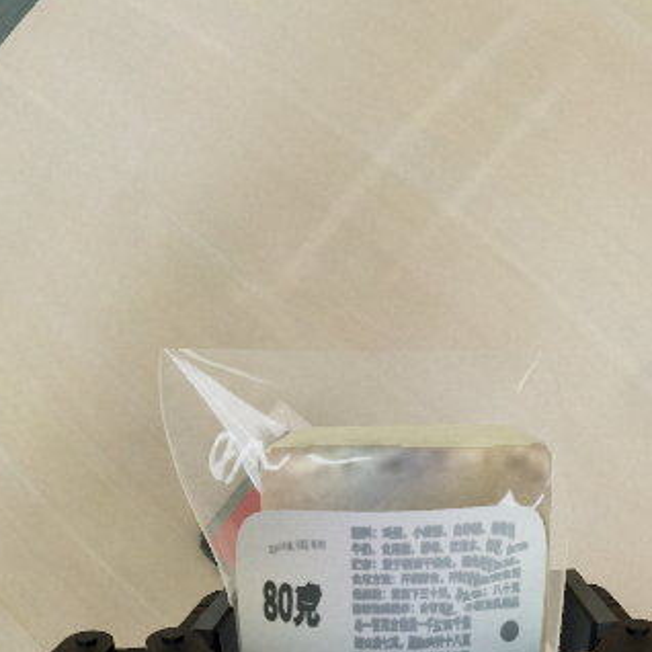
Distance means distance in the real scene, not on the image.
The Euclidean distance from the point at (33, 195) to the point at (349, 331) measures 226 millimetres.
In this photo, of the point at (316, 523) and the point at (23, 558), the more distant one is the point at (23, 558).
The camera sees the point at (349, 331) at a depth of 272 millimetres.
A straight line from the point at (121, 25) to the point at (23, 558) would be 357 millimetres long.
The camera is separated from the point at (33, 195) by 310 millimetres.
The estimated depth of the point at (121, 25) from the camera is 313 millimetres.
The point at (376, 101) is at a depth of 281 millimetres.
